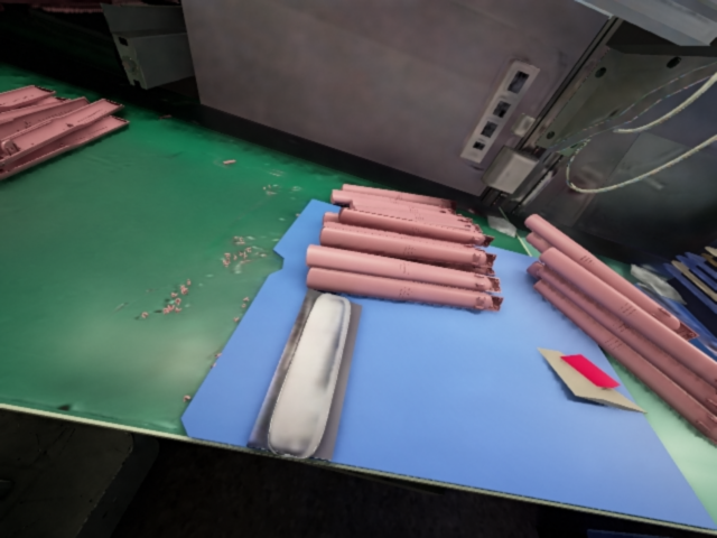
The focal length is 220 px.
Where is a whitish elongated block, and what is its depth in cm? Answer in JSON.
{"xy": [304, 391], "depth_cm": 19.1}
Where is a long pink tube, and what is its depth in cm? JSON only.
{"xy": [388, 270], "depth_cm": 28.8}
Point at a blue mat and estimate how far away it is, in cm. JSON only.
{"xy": [411, 364], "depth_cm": 24.8}
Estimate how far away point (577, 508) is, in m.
0.202
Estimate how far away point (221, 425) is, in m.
0.173
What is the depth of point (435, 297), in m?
0.306
